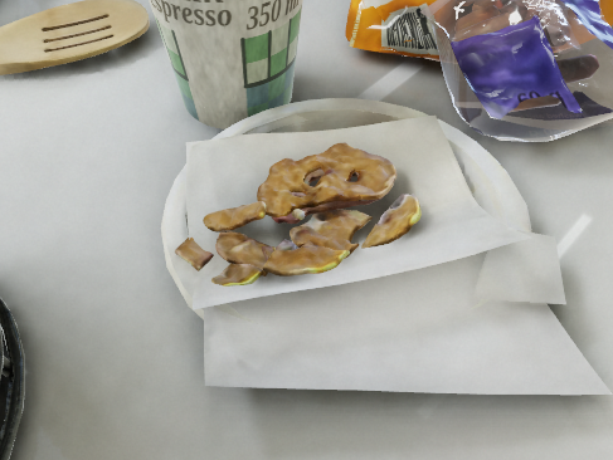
Which lies at the greater depth: the brown snack fragment near <331, 233> or the wooden slotted spoon near <86, 18>?
wooden slotted spoon
Does the camera see the white napkin near <409, 307> from a shorter distance than the snack packet near <525, 45>? True or false?
true
please estimate depth for point <500, 147>
I need it in millimetres. Just the number.
306
Is it point <293, 130> or point <482, 299> that's farther from the camera?
point <293, 130>
distance camera point <400, 37>
I need it in millimetres. Just the number.
345
Depth to point <161, 137>, please. I need it in millimetres. Just the number.
311
